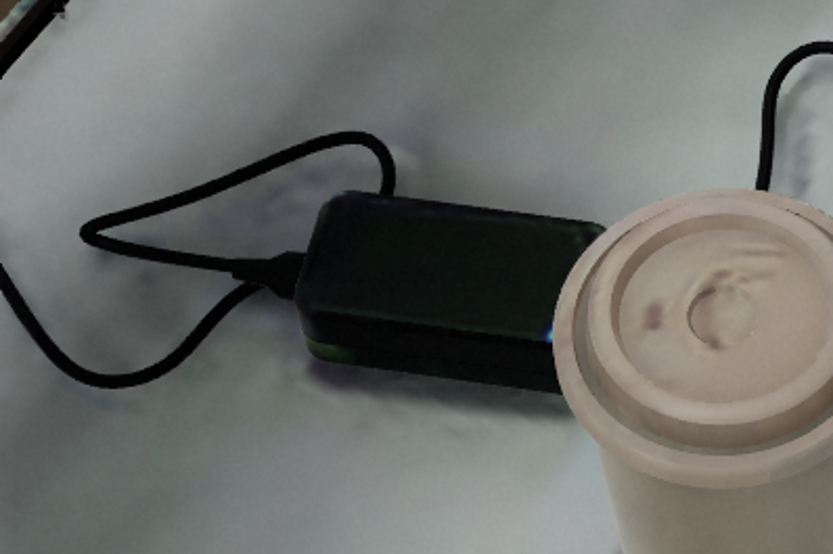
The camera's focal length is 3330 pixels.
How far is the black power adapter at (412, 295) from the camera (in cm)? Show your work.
Physical size ≈ 5.2 cm
Edge pixels: (401, 371), (426, 201)
Size in pixels = √((426 − 401)² + (371 − 201)²) = 172 px
Distance = focal length × physical size ÷ size in pixels = 3330 × 5.2 ÷ 172 = 100.7 cm
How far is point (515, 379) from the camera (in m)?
0.986
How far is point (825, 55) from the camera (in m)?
1.063
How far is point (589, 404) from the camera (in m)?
0.812
